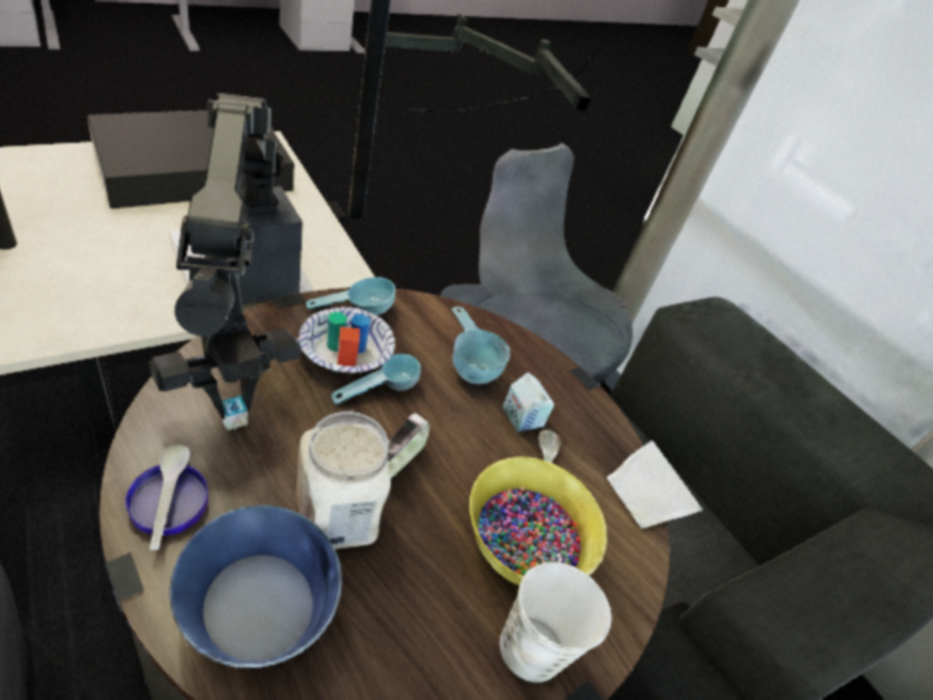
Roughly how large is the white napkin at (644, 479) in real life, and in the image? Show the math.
Real size ≈ 10.7 cm
Edges: (629, 458), (671, 519)
Size in the image = √((671 − 629)² + (519 − 458)²) = 74 px
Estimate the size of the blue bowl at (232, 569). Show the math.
Real size ≈ 17.5 cm
Edges: (169, 586), (340, 586)
Size in the image = 340 − 169 = 171 px
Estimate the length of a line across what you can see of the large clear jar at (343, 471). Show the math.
Real size ≈ 16.5 cm
Edges: (343, 413), (343, 547)
Size in the image = 547 − 413 = 134 px
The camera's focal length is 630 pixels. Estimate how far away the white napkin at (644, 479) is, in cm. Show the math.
Depth = focal length × real size ÷ size in the image = 630 × 10.7 ÷ 74 = 91.1 cm
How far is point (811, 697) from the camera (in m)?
1.066
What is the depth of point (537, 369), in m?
1.068
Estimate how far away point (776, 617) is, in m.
1.163
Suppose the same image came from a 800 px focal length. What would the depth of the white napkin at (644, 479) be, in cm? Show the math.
Depth = focal length × real size ÷ size in the image = 800 × 10.7 ÷ 74 = 115.7 cm
